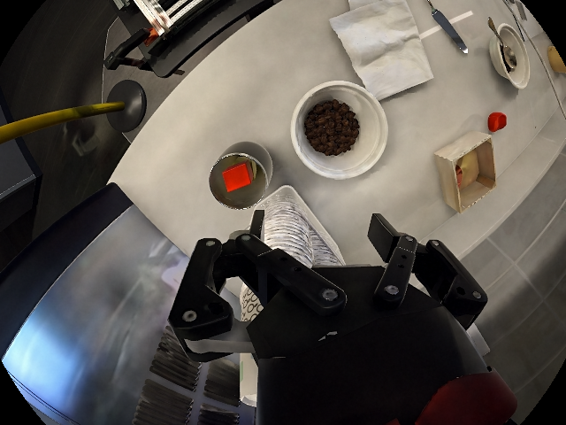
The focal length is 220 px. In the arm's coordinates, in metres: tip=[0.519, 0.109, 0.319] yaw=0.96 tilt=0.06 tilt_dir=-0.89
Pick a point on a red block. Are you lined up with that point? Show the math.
Red block: at (237, 172)
Going straight down, the gripper lands at: (297, 153)
Offset right in the picture ≈ -0.086 m
Offset up in the picture ≈ -0.003 m
Picture right, in the arm's axes = (cos(yaw), sin(yaw)) = (cos(0.96), sin(0.96)) = (0.574, 0.819)
Picture up, in the arm's axes = (-sin(yaw), cos(yaw)) = (-0.819, 0.574)
Move = offset right * picture right + offset up * picture up = -0.086 * (0.574, 0.819) + (-0.003) * (-0.819, 0.574) = (-0.047, -0.072) m
Goal = tip + move = (0.519, 0.109) + (-0.047, -0.072) = (0.472, 0.037) m
Length of the move = sqrt((-0.047)^2 + (-0.072)^2) = 0.086 m
Lined up (within 0.02 m)? 0.086 >= 0.02, so no
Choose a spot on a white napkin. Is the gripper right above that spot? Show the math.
White napkin: at (393, 61)
Going straight down, the gripper lands at: (297, 153)
Offset right in the picture ≈ 0.151 m
Offset up in the picture ≈ 0.185 m
Picture right, in the arm's axes = (cos(yaw), sin(yaw)) = (cos(0.96), sin(0.96)) = (0.574, 0.819)
Picture up, in the arm's axes = (-sin(yaw), cos(yaw)) = (-0.819, 0.574)
Move = offset right * picture right + offset up * picture up = 0.151 * (0.574, 0.819) + 0.185 * (-0.819, 0.574) = (-0.065, 0.230) m
Goal = tip + move = (0.519, 0.109) + (-0.065, 0.230) = (0.454, 0.339) m
Length of the move = sqrt((-0.065)^2 + 0.230^2) = 0.239 m
Lined up (within 0.02 m)? 0.239 >= 0.02, so no
